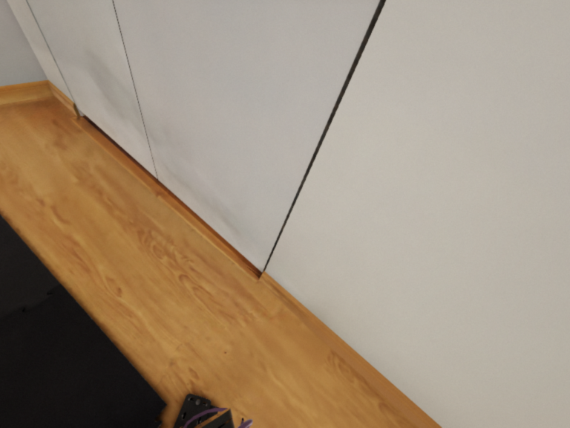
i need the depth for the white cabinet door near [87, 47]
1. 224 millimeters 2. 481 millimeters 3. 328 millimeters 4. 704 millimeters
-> 4.
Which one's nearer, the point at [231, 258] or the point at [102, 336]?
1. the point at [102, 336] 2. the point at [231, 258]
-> 1.
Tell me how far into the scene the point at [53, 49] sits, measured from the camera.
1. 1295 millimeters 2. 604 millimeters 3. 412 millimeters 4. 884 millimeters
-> 4.
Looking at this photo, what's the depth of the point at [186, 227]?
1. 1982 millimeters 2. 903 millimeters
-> 2.
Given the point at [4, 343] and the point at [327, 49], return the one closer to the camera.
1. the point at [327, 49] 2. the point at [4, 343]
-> 1.
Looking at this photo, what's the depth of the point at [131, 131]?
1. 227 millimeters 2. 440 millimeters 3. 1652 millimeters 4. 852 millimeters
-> 4.
